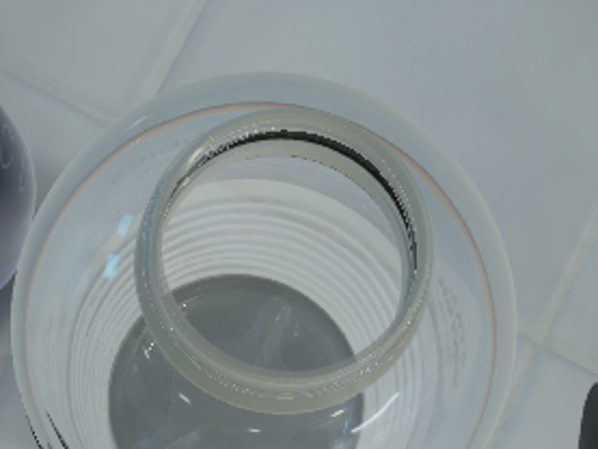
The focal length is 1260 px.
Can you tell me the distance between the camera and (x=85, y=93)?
12.27 inches

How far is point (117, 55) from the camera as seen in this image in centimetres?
31.4

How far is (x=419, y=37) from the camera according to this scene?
12.64 inches

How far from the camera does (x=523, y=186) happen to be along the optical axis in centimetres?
31.5

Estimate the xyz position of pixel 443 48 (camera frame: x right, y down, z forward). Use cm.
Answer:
(3.6, -4.4, 32.1)

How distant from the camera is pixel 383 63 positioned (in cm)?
31.9

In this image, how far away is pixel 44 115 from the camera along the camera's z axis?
31.0cm

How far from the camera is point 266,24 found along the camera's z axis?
319mm

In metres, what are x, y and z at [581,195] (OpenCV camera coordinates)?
(0.069, -0.007, 0.315)

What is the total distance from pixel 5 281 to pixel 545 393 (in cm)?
13.1

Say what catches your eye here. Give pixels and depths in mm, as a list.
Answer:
- clear water bottle [221, 255]: 268 mm

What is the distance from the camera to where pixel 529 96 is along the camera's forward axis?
0.320 metres
